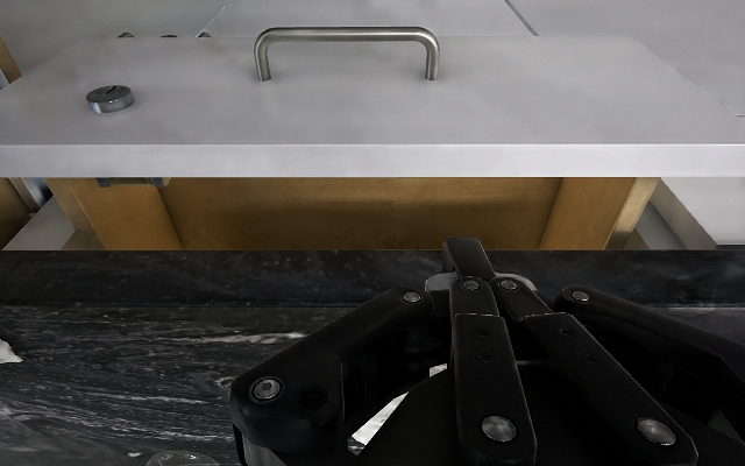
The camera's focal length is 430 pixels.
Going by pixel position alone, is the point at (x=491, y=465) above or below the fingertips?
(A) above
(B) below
B
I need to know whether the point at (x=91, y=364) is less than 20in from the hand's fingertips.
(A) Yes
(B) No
A
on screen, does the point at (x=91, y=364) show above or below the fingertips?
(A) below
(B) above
A
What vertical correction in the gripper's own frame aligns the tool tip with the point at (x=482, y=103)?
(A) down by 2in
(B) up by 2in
B
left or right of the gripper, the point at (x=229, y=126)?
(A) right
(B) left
B
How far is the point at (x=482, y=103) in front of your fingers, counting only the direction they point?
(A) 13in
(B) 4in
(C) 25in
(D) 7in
B
